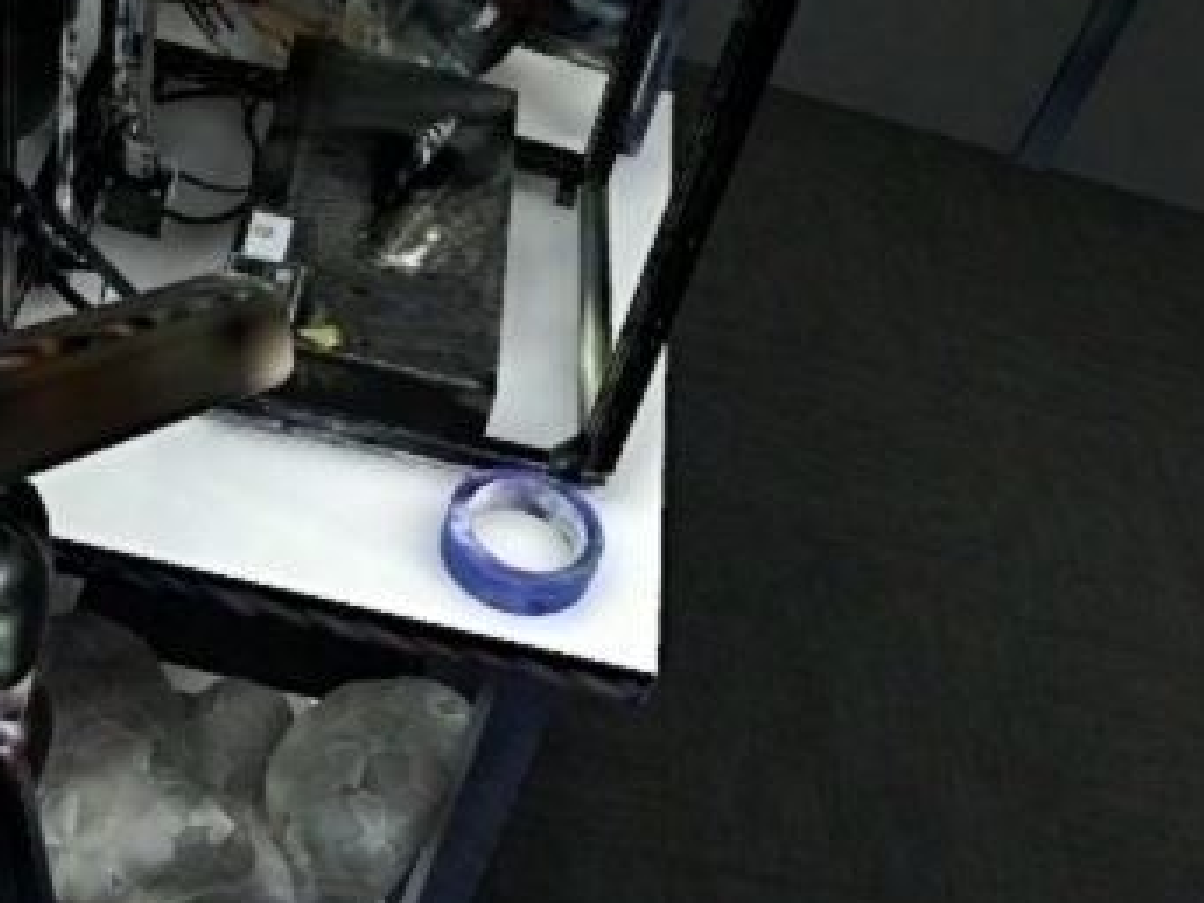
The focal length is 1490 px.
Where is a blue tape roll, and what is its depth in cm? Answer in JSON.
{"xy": [575, 512], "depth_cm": 95.4}
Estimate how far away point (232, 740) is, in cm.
116.8
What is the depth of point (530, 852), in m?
1.87
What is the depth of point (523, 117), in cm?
133.3
